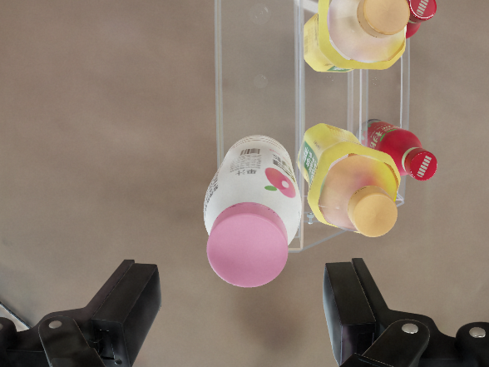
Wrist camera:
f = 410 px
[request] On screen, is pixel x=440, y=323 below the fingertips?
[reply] Yes.
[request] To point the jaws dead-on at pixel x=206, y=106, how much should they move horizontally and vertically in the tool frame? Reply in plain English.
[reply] About 71 mm to the left and 48 mm up.
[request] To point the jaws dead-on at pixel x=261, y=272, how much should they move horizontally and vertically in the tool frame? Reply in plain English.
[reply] About 8 mm to the right and 9 mm down.
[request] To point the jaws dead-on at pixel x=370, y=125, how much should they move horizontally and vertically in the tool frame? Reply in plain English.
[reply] About 133 mm to the right and 30 mm up.
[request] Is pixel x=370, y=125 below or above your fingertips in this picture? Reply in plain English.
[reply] Pixel x=370, y=125 appears above the fingertips in the picture.
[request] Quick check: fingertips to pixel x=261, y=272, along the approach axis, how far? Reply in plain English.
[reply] That'd be 18 mm.
